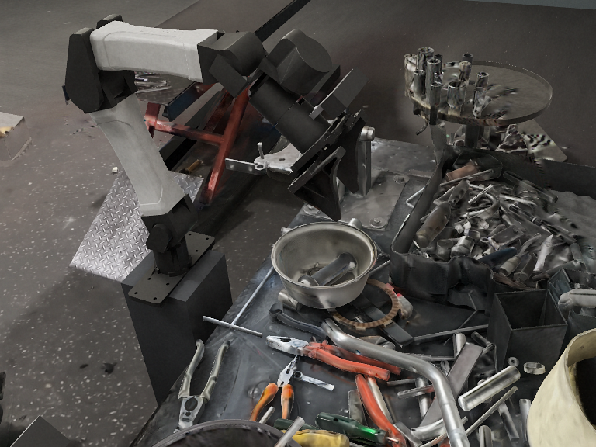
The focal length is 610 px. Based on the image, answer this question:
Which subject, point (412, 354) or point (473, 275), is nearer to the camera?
point (412, 354)

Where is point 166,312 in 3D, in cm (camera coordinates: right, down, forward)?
(-23.9, 16.2, 110.0)

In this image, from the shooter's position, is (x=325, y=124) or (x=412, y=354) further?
(x=412, y=354)

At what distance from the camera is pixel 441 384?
2.695ft

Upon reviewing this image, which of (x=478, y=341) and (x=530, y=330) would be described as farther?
(x=478, y=341)

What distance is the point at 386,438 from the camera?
0.786 meters

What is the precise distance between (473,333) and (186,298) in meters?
0.487

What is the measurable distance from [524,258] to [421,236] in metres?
0.184

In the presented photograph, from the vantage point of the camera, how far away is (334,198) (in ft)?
2.722

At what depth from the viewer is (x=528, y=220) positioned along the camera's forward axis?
113.2 centimetres

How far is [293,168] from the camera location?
0.832 meters

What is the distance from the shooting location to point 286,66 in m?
0.763

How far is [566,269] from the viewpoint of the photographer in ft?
3.017

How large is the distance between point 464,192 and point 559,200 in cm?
19.7

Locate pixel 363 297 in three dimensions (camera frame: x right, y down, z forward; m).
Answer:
(0.110, 0.125, 1.017)

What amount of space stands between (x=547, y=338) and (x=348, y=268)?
13.27 inches

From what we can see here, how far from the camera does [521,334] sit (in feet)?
2.751
